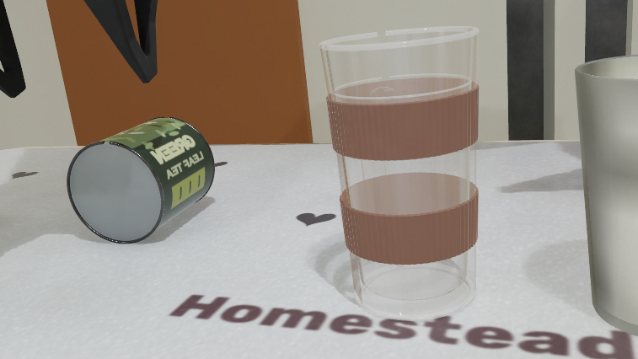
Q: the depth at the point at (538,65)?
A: around 808 mm
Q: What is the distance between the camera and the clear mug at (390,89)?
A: around 262 mm
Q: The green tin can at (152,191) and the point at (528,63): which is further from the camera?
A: the point at (528,63)
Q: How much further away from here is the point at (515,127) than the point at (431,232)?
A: around 565 mm
